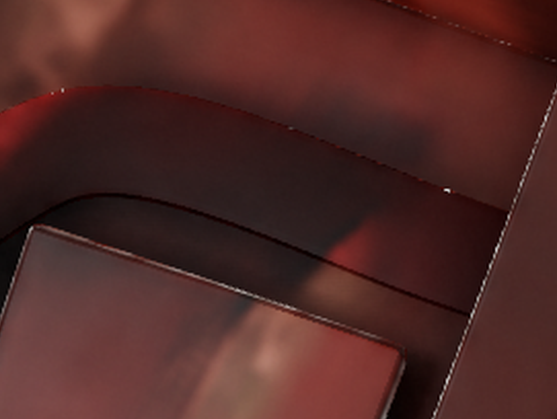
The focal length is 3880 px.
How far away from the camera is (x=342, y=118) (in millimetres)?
573

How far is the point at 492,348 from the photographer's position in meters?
0.521

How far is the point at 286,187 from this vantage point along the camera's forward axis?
56.7 centimetres

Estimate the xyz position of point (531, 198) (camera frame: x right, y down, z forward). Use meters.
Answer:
(0.034, -0.002, 0.526)

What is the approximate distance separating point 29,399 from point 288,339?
0.124 ft

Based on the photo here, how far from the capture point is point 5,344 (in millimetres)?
555

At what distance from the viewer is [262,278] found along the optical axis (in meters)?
0.568

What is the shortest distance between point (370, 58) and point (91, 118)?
0.043 m

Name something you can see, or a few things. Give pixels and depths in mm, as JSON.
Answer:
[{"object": "dark red curved strip", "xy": [159, 146], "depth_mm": 569}]

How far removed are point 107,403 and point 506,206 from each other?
67 millimetres

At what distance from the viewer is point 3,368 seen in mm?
554

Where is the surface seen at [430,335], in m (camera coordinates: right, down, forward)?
(0.022, 0.018, 0.566)

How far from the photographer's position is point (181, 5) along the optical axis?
577mm

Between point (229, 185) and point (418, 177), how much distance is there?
2.8 cm

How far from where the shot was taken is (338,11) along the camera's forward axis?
577 millimetres
